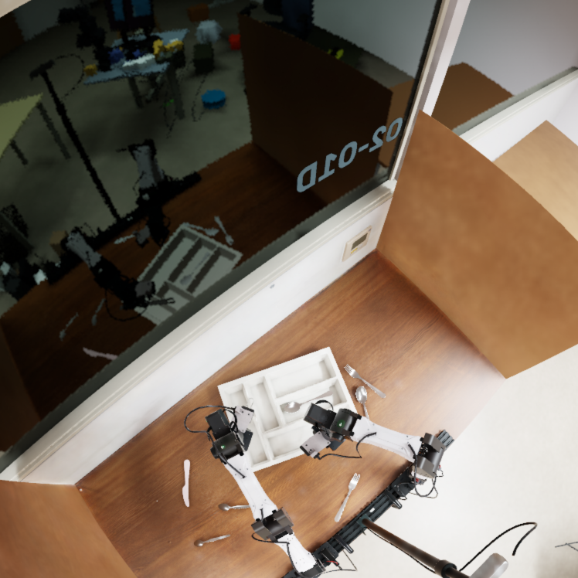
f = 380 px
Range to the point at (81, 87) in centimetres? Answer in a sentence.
From the lens, the point at (81, 87) is about 40.2 centimeters away.
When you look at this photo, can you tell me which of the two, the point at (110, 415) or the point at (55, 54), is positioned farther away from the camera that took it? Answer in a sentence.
Of the point at (110, 415) and the point at (55, 54), the one sitting further away is the point at (110, 415).
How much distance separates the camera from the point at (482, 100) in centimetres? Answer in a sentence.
Looking through the camera, the point at (482, 100) is about 133.4 centimeters away.
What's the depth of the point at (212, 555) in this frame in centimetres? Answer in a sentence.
The camera depth at the point at (212, 555) is 107.7 centimeters.
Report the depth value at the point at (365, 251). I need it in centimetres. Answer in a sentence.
Judging by eye, the point at (365, 251) is 157.5 centimeters from the camera.
